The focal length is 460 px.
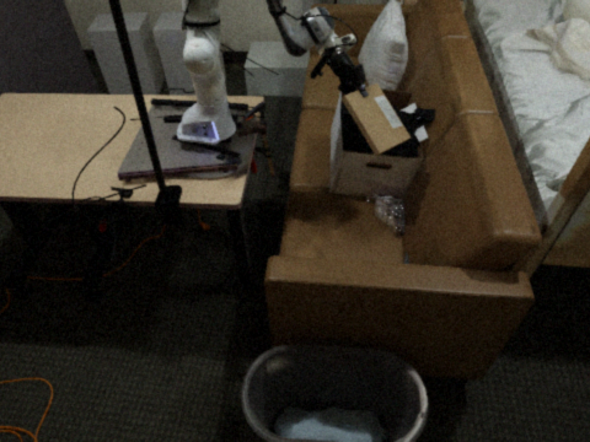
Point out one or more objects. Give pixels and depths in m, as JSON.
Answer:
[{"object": "flat brown cardboard box", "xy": [390, 127], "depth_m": 1.591}, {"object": "cream blanket", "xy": [578, 38], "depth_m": 2.084}, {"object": "sofa", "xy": [445, 227], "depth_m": 1.501}]

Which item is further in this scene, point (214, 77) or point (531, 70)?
point (531, 70)

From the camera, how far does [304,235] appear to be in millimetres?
1803

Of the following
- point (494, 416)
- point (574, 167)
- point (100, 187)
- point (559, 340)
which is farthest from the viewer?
point (559, 340)

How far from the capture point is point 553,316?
2.085m

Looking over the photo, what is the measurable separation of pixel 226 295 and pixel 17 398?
970mm

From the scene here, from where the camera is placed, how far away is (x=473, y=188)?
1447 mm

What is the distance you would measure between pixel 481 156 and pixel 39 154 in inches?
63.74

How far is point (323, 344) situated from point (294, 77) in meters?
2.112

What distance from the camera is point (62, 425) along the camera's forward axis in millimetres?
1802

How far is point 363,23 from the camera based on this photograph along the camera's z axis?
265.2 cm

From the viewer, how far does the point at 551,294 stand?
216.1 cm

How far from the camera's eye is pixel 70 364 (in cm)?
197.4

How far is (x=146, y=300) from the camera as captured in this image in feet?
7.165

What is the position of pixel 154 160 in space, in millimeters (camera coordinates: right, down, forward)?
(-447, -193, 1433)

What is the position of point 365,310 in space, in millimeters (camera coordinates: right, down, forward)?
(223, 282, 1450)

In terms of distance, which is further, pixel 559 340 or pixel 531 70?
pixel 531 70

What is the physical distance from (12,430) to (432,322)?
168.1cm
